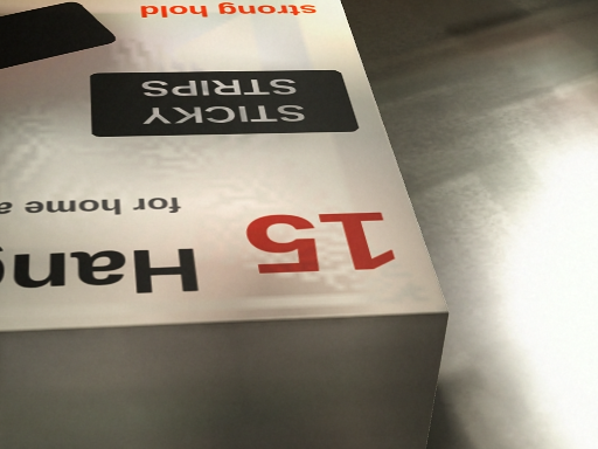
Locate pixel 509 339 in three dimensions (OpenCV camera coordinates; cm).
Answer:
(5.9, 3.2, 39.2)

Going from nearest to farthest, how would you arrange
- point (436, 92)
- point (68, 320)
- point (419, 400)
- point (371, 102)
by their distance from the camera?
point (68, 320) → point (419, 400) → point (371, 102) → point (436, 92)

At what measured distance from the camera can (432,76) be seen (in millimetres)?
494

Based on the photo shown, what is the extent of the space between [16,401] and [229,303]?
0.047 m

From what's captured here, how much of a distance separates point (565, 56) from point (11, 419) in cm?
27.8

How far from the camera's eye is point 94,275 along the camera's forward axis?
289 millimetres

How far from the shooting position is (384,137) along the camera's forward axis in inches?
13.40

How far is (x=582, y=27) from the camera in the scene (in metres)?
0.510

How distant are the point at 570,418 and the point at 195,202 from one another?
123mm

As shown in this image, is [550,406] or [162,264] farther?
[550,406]

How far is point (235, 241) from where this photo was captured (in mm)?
301

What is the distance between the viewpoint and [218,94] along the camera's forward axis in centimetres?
35.2

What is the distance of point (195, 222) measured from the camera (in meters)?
0.306

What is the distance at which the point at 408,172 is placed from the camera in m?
0.453

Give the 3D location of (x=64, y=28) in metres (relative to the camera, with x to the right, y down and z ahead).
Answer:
(-0.062, -0.052, 0.374)

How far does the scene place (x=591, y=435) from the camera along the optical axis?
0.363 meters

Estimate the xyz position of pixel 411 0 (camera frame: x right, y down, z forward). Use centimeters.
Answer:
(4.3, -8.5, 53.4)

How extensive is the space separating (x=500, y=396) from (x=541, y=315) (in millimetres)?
34

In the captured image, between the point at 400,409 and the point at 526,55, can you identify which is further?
the point at 526,55

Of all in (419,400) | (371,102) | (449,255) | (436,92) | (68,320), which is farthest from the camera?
(436,92)

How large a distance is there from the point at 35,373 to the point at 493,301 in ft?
0.543

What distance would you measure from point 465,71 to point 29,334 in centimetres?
25.8

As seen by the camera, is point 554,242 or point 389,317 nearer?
point 389,317
